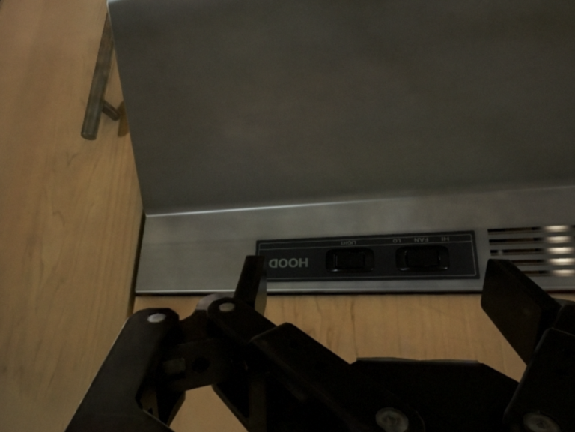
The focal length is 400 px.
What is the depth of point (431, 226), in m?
0.26
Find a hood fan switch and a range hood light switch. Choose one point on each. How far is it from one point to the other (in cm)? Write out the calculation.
Hood fan switch: at (430, 259), depth ≈ 24.5 cm
Range hood light switch: at (347, 262), depth ≈ 25.9 cm
Difference across the image ≈ 4.9 cm
Depth difference = 25.9 - 24.5 = 1.4 cm
Straight-line distance = √(difference across the image² + depth difference²) = √(4.9² + 1.4²) = 5.1 cm
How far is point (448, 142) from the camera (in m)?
0.23
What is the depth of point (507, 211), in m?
0.25
